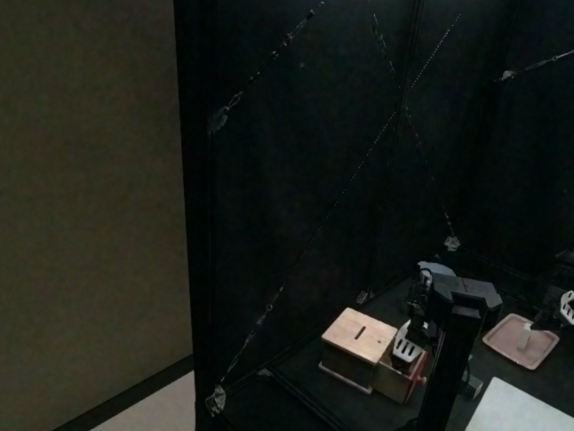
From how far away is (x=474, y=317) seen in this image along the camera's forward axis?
1.797 feet

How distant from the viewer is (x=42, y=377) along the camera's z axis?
57.41 inches

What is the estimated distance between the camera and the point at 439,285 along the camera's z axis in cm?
58.1

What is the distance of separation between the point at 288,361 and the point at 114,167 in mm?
852

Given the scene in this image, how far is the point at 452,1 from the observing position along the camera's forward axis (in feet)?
3.50

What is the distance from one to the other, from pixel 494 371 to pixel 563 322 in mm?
222

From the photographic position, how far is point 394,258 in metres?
1.39

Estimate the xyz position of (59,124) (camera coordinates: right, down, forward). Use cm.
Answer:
(-66.7, -26.6, 121.7)

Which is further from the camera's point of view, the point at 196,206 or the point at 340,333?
the point at 340,333

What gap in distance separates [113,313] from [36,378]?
0.32 m

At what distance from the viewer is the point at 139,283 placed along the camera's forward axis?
1.61m

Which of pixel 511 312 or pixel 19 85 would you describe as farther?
pixel 511 312

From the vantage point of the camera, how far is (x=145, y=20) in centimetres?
128.2

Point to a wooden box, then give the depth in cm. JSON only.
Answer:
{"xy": [348, 338], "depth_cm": 101.5}

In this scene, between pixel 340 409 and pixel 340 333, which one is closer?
pixel 340 409

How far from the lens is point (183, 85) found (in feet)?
2.05

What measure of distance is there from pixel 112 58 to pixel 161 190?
47.6cm

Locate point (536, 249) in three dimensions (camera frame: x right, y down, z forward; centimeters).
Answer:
(92.0, 12.5, 148.3)
